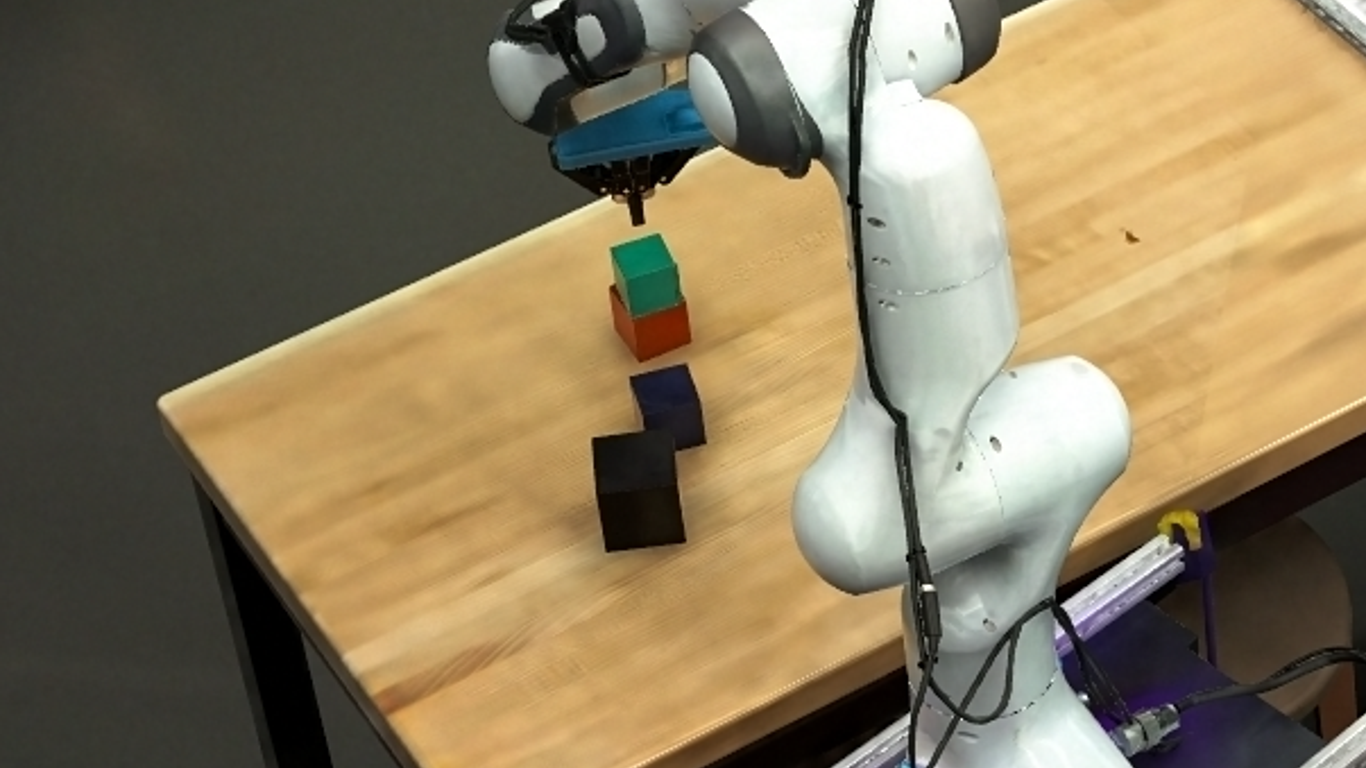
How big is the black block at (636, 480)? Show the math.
Real size ~ 9.3 cm
Endpoints: (631, 433), (645, 547)
Size in the image = sqrt((645 - 631)**2 + (547 - 433)**2) = 115 px
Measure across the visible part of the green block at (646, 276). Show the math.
Real size ~ 6.1 cm
Endpoints: (635, 240), (657, 310)
Size in the image = sqrt((657 - 635)**2 + (310 - 240)**2) = 73 px
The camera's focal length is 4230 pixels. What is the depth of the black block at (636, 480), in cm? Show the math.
Depth = focal length * real size / size in the image = 4230 * 9.3 / 115 = 342.1 cm
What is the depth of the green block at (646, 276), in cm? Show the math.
Depth = focal length * real size / size in the image = 4230 * 6.1 / 73 = 353.5 cm
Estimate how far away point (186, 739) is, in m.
4.644
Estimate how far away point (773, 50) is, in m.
2.780
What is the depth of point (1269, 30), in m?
3.838
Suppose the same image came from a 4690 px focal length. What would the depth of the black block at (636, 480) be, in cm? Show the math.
Depth = focal length * real size / size in the image = 4690 * 9.3 / 115 = 379.3 cm
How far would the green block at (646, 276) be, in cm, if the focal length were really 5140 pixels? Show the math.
Depth = focal length * real size / size in the image = 5140 * 6.1 / 73 = 429.5 cm
